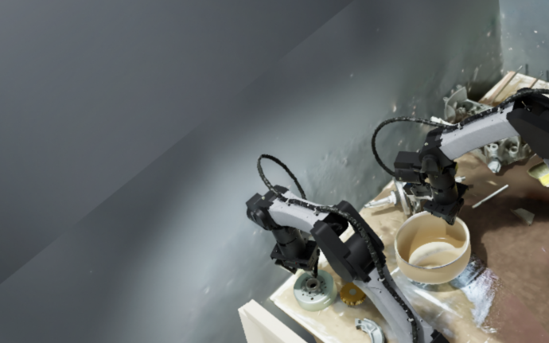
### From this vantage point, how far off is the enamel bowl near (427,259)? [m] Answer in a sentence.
The distance between the lens and the enamel bowl near (427,259) is 1.61 meters.

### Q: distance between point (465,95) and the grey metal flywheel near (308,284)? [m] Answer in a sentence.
As the crow flies, point (465,95) to the grey metal flywheel near (308,284) is 0.73 meters.

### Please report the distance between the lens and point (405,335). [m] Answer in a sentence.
Relative to the camera, point (405,335) sits at a depth of 1.27 meters.

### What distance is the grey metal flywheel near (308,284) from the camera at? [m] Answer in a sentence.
Along the camera's viewing axis, the grey metal flywheel near (308,284) is 1.64 meters out.

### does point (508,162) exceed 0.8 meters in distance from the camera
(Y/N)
Y

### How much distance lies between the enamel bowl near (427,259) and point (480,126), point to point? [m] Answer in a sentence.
A straight line from the enamel bowl near (427,259) to point (480,126) would be 0.43 meters long.

